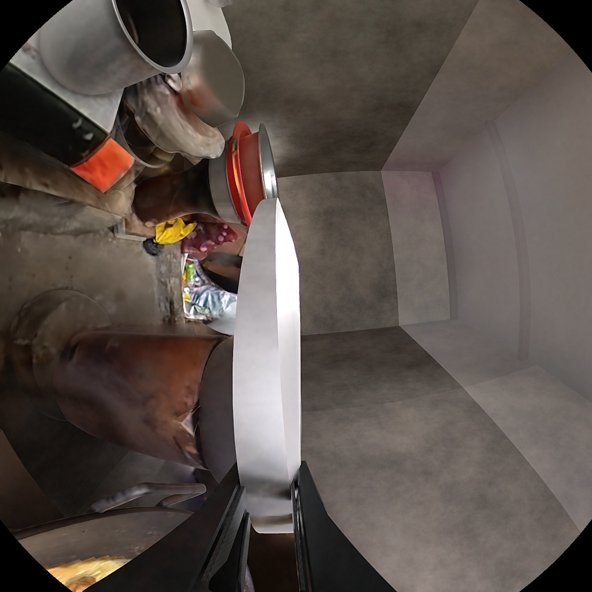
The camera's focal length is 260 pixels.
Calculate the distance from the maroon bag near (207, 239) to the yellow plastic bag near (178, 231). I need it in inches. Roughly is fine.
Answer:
My estimate is 11 in.
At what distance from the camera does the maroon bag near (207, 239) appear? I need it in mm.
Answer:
Roughly 1641 mm.
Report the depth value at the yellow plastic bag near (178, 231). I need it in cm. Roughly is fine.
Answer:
It's roughly 138 cm from the lens.
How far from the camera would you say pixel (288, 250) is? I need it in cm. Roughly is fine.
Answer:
Maybe 11 cm.
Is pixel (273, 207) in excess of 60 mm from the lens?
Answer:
Yes.
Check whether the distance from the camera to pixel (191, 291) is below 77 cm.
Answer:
No.
